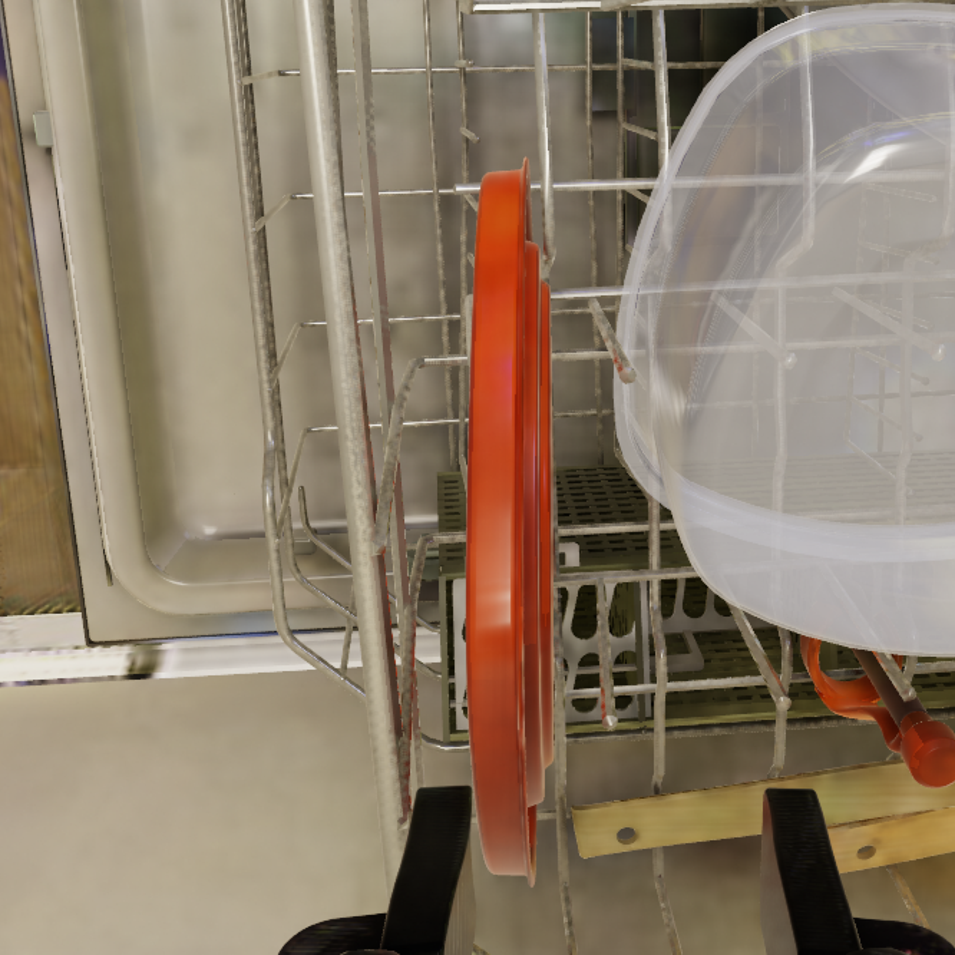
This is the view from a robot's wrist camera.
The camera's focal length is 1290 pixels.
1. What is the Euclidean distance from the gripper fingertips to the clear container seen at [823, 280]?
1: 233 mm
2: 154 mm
2
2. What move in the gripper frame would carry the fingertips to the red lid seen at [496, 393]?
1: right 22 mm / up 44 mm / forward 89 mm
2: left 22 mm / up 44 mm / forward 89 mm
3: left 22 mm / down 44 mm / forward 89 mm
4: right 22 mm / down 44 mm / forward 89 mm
2
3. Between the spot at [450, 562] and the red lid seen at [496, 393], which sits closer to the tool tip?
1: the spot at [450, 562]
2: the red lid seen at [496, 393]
2
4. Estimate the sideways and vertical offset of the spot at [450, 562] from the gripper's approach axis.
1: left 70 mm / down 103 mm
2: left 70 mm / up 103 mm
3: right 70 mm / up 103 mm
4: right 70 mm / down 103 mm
1
